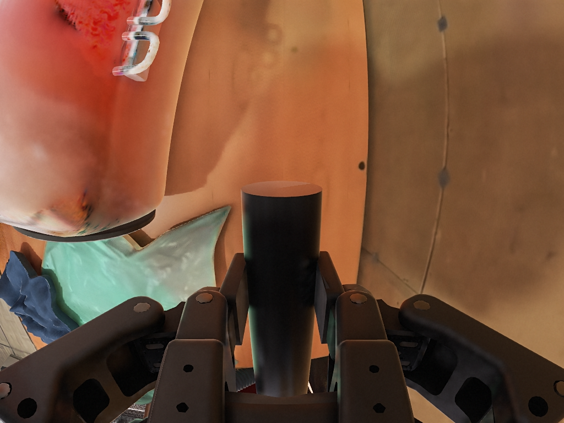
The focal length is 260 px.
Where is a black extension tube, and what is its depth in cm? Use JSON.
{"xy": [287, 260], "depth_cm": 9.0}
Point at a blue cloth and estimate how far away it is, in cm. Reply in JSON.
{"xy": [19, 283], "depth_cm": 21.5}
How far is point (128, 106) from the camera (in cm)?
11.9
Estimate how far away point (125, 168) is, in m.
0.132
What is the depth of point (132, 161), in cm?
13.8
